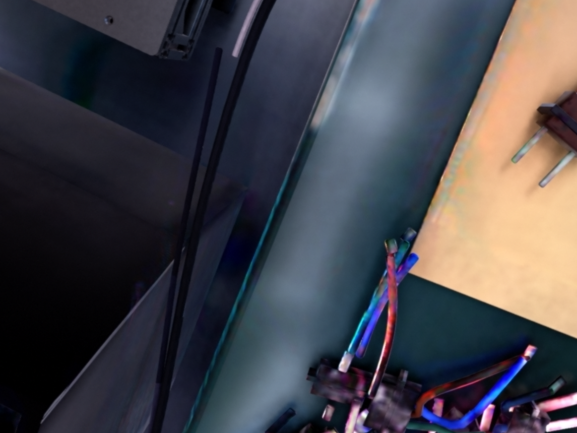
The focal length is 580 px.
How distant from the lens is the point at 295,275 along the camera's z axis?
0.248 metres

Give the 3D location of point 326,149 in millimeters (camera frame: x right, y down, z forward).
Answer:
(15, -27, 235)

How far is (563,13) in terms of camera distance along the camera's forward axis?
0.211 metres

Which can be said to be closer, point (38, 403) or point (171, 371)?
point (171, 371)

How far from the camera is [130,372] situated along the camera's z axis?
0.660m

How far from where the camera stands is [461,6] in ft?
0.713

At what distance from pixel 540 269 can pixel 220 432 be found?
0.523 ft

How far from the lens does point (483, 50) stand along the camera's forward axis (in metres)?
0.220

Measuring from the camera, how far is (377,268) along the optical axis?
244 mm

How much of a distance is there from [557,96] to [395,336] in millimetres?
116

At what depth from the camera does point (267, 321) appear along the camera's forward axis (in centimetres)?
25.4

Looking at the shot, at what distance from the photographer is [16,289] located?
437 mm

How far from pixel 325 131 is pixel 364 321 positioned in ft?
0.253

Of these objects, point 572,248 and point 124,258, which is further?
point 124,258

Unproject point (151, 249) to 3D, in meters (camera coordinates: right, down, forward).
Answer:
(-0.144, 0.035, 0.610)

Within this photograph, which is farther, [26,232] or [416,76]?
[26,232]
